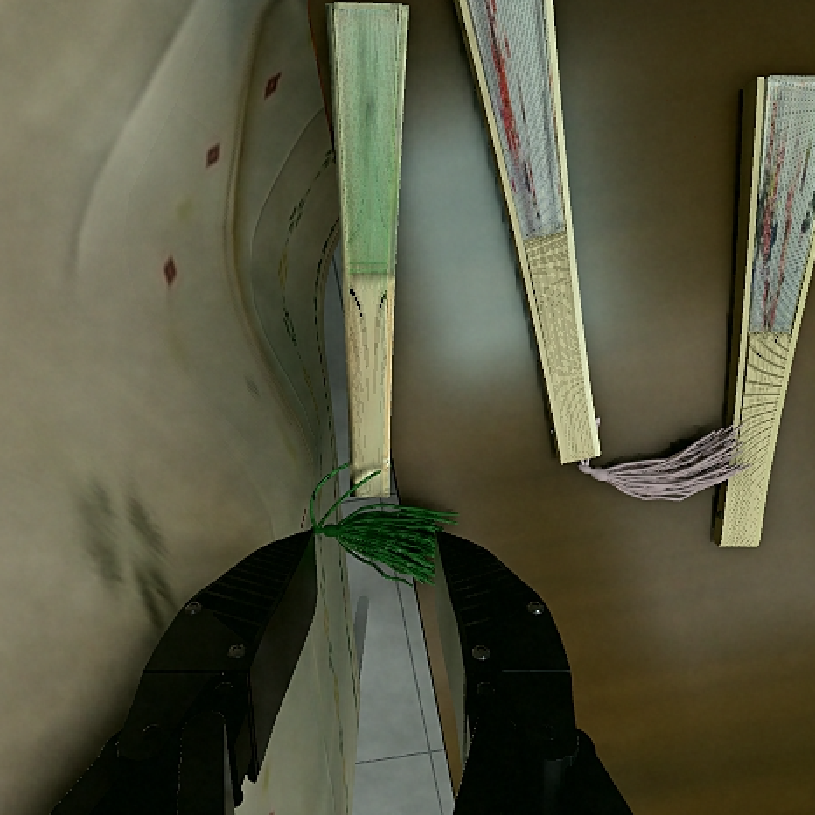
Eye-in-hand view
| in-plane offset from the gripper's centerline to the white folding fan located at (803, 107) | right: 17.4 cm / up: 15.9 cm |
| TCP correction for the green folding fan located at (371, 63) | left: 0.4 cm / up: 17.5 cm |
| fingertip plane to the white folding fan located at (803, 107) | 8.3 cm |
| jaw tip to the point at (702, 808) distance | 27.7 cm |
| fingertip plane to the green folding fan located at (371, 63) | 8.4 cm |
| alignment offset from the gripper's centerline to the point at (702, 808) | right: 17.6 cm / down: 20.0 cm |
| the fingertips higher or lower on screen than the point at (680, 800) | higher |
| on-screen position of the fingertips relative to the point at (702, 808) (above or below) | above |
